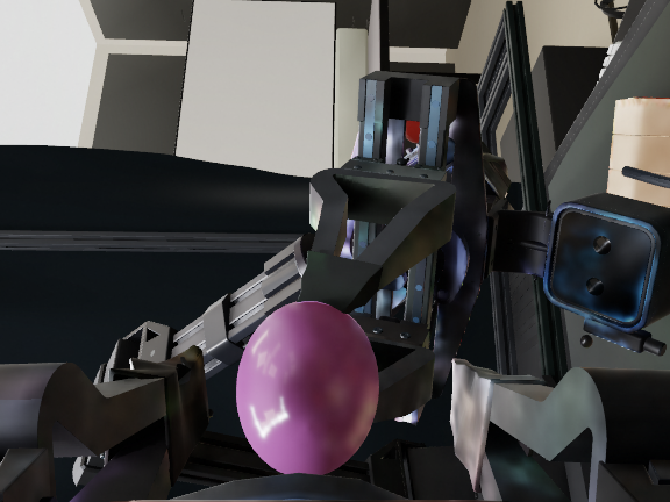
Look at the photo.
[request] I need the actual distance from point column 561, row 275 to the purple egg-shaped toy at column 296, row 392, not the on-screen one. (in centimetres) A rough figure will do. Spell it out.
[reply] Seventeen centimetres
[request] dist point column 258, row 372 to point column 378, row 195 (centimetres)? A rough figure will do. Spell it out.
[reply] Ten centimetres
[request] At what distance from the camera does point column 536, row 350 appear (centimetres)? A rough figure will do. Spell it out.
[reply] Seventy-nine centimetres
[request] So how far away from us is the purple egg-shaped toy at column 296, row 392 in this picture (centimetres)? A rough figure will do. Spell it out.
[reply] Eighteen centimetres
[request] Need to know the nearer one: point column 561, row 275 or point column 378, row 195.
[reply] Point column 378, row 195
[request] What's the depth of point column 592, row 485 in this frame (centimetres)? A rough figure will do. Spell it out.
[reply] Nine centimetres
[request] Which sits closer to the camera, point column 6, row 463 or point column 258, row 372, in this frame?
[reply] Point column 6, row 463
